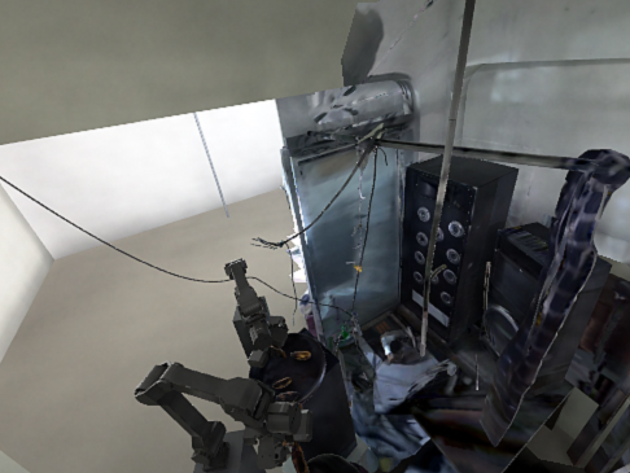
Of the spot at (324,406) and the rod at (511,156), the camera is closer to the rod at (511,156).
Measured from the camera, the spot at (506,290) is 1.46 m away.
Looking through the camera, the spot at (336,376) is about 1.19 m away.
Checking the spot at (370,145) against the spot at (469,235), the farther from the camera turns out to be the spot at (469,235).
